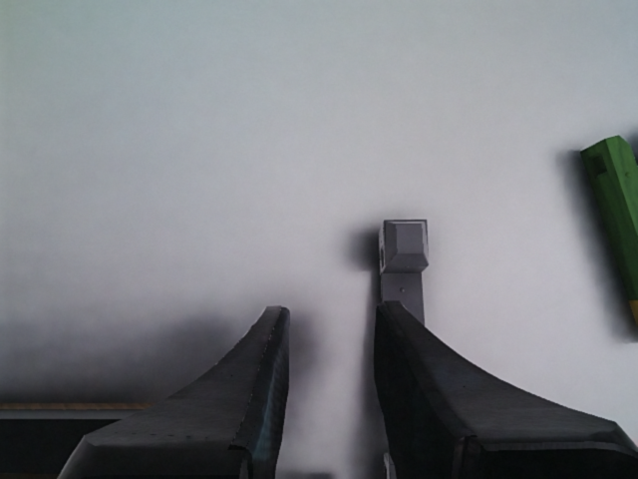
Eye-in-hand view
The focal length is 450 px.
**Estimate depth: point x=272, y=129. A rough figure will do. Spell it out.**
sixteen centimetres

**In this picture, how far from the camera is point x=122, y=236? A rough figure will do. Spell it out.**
sixteen centimetres

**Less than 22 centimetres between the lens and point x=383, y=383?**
yes

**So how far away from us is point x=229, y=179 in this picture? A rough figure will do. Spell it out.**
sixteen centimetres

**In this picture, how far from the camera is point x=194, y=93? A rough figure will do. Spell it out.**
seventeen centimetres

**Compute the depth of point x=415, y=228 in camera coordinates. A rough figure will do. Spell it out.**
fourteen centimetres

